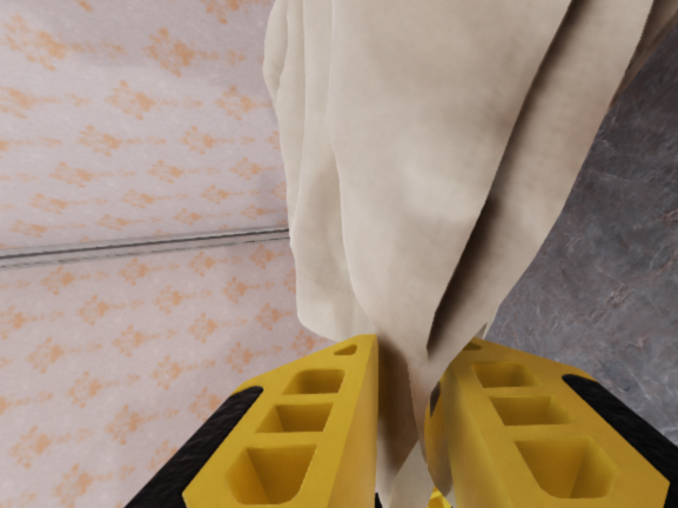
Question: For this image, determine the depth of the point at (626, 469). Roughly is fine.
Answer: 4 cm

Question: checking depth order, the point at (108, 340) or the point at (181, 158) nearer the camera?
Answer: the point at (181, 158)

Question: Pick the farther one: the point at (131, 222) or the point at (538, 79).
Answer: the point at (131, 222)

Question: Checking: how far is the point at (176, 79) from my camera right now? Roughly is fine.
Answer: 45 cm

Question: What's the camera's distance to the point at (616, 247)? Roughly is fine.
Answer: 19 cm

